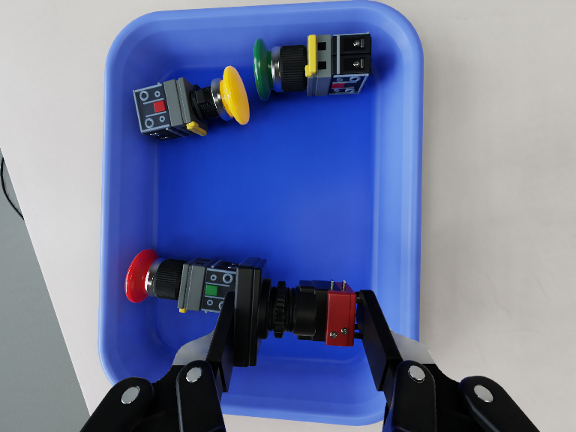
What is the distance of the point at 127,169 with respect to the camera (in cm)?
19.0

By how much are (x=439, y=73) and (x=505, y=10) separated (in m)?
0.065

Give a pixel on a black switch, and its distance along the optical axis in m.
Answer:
(321,322), 0.122 m

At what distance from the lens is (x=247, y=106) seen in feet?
0.621

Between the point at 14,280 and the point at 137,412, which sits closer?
the point at 137,412

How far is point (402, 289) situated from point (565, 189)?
5.80 inches

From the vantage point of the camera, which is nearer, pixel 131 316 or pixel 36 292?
pixel 131 316

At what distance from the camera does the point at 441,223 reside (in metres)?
0.193

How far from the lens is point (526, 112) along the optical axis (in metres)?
0.188

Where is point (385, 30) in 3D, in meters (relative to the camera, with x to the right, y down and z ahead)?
(0.065, -0.125, 0.169)

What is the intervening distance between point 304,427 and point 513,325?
17.9 centimetres

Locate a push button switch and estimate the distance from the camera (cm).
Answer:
(205, 277), 17.6 cm

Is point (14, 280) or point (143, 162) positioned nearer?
point (143, 162)

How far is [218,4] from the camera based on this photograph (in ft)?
0.689

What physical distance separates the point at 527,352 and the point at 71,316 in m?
0.369

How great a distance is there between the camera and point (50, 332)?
103.2 cm

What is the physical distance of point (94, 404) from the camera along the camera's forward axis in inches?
8.54

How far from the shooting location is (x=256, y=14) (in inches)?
6.76

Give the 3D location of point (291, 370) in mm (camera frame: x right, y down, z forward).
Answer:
(3, 118, 193)
